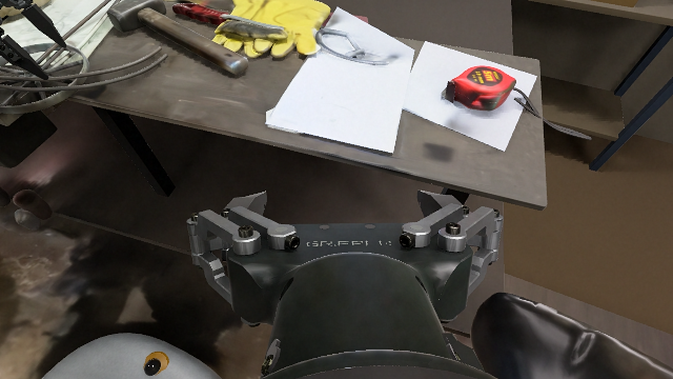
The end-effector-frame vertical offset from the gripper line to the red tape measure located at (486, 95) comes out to 6 cm up.
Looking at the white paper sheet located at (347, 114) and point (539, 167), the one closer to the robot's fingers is the white paper sheet located at (347, 114).
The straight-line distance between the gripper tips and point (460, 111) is 35 cm.
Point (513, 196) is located 28 cm from the end effector's fingertips.
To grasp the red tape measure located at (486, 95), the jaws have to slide right.
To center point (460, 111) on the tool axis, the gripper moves 19 cm right and 3 cm up.
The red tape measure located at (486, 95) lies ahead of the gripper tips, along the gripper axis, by 27 cm.
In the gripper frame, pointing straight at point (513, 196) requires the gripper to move down.
